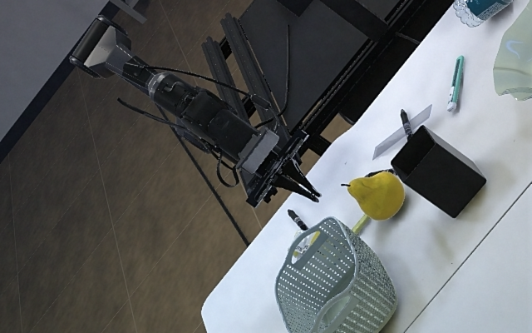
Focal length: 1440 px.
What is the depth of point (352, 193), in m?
2.200
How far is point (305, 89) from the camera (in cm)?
279.9
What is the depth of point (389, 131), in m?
2.394
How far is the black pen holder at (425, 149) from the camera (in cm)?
211.0
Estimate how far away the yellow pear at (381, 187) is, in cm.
220.6
